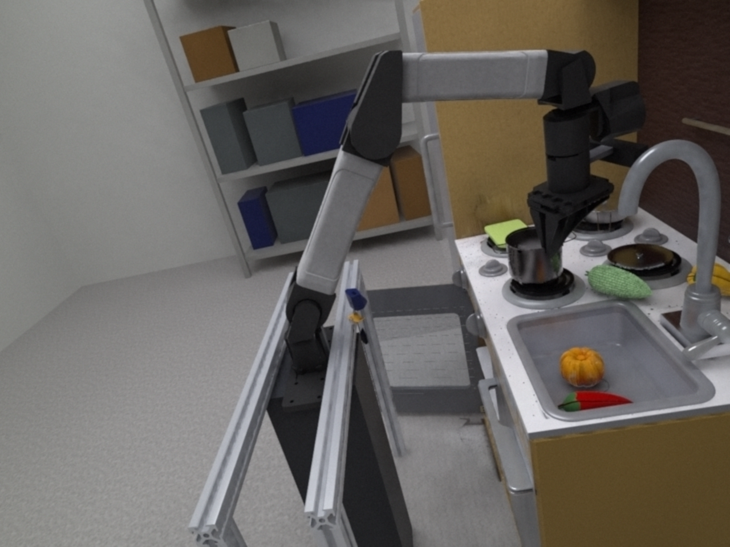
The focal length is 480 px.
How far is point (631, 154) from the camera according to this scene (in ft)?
2.17

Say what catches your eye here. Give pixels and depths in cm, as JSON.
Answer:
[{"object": "green bitter melon", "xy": [601, 280], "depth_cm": 72.2}, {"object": "orange pumpkin", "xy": [577, 364], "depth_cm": 64.8}, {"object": "dark pot lid", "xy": [645, 260], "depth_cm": 76.0}, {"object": "tap lever", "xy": [704, 345], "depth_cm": 55.1}]

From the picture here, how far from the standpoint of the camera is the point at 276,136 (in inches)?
88.71

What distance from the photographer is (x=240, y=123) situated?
232.2 centimetres

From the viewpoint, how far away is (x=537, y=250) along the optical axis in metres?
0.72

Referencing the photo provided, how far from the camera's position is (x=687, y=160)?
0.51 m

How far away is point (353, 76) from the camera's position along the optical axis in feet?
7.99

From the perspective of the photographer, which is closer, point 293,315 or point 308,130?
point 293,315

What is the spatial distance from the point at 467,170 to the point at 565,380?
1.581 ft

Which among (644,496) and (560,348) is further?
(560,348)

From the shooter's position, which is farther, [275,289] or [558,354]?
[275,289]

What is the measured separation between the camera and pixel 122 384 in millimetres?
1818

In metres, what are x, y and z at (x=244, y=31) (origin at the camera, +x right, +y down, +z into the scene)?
(-0.524, -1.054, 2.092)

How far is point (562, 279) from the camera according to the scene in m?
0.77

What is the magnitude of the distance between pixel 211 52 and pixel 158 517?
1862mm

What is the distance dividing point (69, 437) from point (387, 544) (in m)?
1.27

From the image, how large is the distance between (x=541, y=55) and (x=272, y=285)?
1.91 meters

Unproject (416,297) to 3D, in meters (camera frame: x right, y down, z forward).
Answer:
(0.122, 0.056, 1.136)
